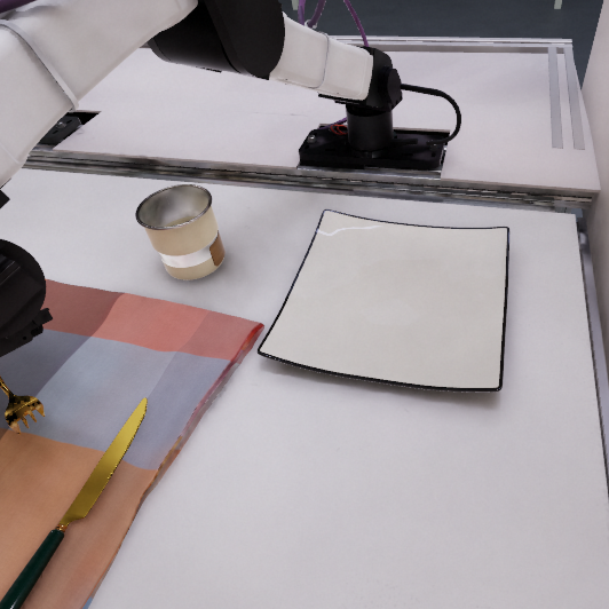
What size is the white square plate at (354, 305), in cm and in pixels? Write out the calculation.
Actual size ≈ 21.9 cm
Opposite edges: (288, 291), (506, 312)
Size in the image = √((506 - 288)² + (312 - 291)²) = 219 px
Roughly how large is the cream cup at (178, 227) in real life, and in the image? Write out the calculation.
Actual size ≈ 10.5 cm
Opposite edges: (168, 186), (191, 279)
Size in the image = √((191 - 168)² + (279 - 186)²) = 96 px
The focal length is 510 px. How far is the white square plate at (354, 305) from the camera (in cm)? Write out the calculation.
Distance from the camera = focal length · actual size / size in the image = 510 · 21.9 / 219 = 51.0 cm
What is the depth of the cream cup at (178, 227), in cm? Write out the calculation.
Distance from the camera = focal length · actual size / size in the image = 510 · 10.5 / 96 = 55.8 cm
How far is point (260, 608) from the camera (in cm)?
33.1
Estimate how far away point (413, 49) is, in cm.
102.7
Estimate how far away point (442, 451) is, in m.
0.401
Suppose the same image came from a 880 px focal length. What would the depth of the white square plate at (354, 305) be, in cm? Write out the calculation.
Distance from the camera = focal length · actual size / size in the image = 880 · 21.9 / 219 = 88.0 cm
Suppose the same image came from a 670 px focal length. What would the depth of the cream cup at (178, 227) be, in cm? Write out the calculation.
Distance from the camera = focal length · actual size / size in the image = 670 · 10.5 / 96 = 73.3 cm
